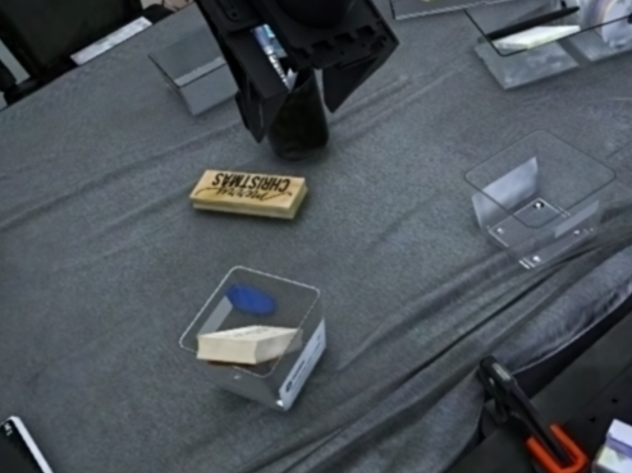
- larger camera distance the clear plastic holder at (x=491, y=194) or pixel (x=562, y=32): pixel (x=562, y=32)
- the wooden block at (x=268, y=191) or pixel (x=485, y=275) farther away: wooden block at (x=268, y=191)
- pixel (x=569, y=375) vs pixel (x=136, y=139) closest: pixel (x=569, y=375)
- range to pixel (x=481, y=230) (centimeters): 73.7
- depth at pixel (x=435, y=280) (centimeters): 70.7
